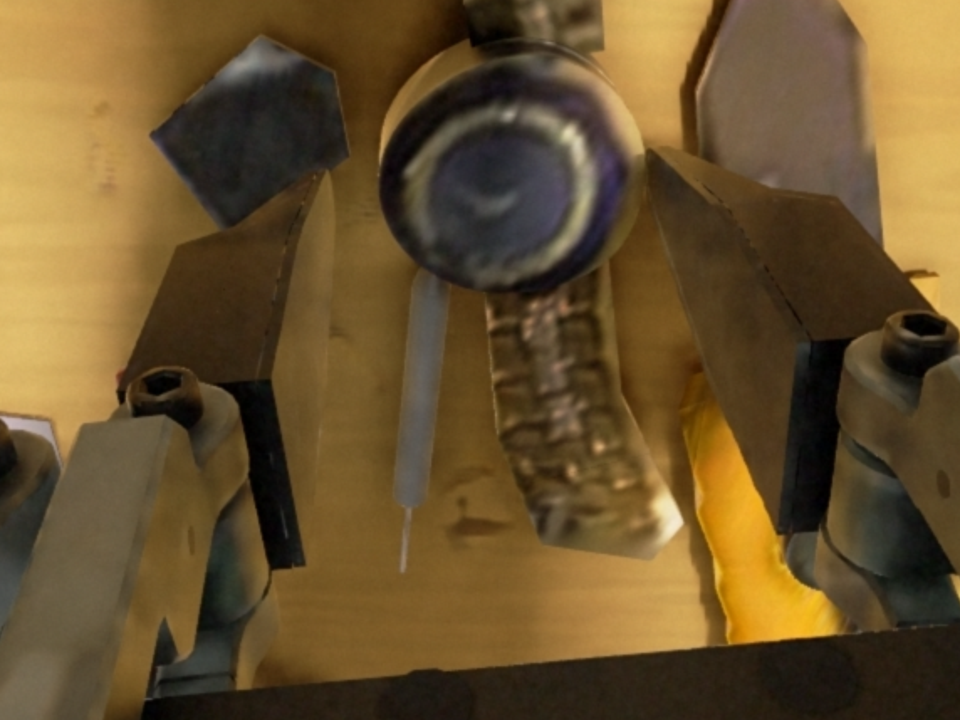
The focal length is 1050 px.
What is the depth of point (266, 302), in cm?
9.4
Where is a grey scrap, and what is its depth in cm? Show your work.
Pixel: (244, 140)
Opposite edges: (186, 186), (335, 72)
Span in the image = sqrt((335 - 186)^2 + (186 - 72)^2) = 188 px
True span: about 2.7 cm
Depth = focal length * true span / span in the image = 1050 * 2.7 / 188 = 15.1 cm
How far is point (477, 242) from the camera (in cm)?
14.2
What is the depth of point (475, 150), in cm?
13.5
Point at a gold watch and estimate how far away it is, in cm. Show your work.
Pixel: (490, 210)
Opposite edges: (379, 199), (646, 171)
Span in the image = sqrt((646 - 379)^2 + (199 - 171)^2) = 268 px
True span: about 3.5 cm
Depth = focal length * true span / span in the image = 1050 * 3.5 / 268 = 13.7 cm
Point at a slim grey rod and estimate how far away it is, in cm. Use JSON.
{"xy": [417, 383], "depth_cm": 16.2}
